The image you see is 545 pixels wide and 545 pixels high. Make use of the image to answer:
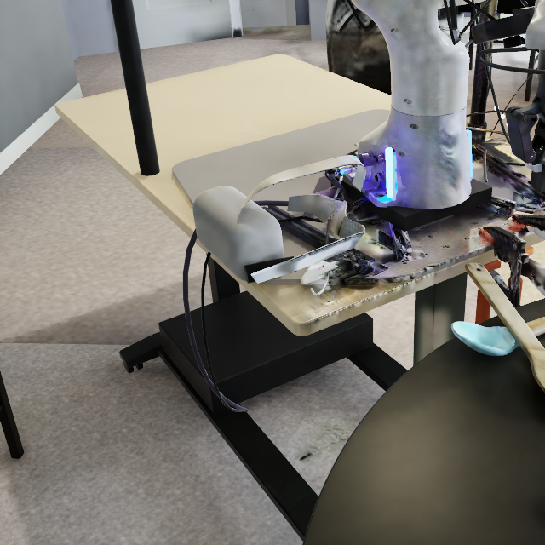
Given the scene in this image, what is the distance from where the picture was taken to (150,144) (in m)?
1.435

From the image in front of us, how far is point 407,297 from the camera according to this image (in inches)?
91.80

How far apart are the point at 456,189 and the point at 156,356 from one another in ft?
3.844

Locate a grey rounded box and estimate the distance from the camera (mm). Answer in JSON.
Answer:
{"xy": [234, 215], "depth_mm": 1051}

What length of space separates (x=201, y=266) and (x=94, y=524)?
3.620 feet

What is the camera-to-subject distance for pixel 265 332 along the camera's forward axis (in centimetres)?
193.6

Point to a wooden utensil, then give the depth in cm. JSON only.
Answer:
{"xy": [495, 300], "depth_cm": 91.6}

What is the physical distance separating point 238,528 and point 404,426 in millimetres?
947

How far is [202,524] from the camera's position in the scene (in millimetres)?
1632

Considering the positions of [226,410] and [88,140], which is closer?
[88,140]

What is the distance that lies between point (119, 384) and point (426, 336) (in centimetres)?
106.3

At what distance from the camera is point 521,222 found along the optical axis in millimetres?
1144

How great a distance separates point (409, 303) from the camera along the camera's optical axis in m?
2.303

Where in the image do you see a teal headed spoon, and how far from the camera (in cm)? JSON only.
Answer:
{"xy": [483, 339], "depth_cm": 87.9}

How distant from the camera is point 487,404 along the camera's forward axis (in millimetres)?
796

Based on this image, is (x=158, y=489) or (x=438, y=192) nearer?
(x=438, y=192)

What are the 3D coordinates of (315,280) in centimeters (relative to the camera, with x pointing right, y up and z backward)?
(6.1, -1.1, -106.4)

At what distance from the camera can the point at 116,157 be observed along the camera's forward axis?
5.115 feet

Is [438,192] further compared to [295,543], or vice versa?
[295,543]

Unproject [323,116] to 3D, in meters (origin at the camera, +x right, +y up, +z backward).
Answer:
(0.113, 0.348, -1.684)
